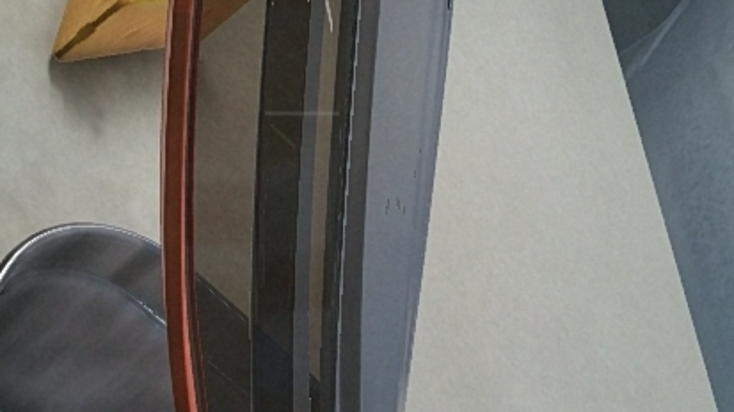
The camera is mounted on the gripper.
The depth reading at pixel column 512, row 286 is 54.8 cm.
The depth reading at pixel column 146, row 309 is 31.4 cm.
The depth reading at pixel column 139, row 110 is 43.2 cm.
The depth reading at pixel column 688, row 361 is 62.9 cm.
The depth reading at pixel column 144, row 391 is 32.6 cm.
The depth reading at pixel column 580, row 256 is 60.2 cm.
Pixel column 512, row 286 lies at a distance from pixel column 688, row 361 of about 12.0 cm.
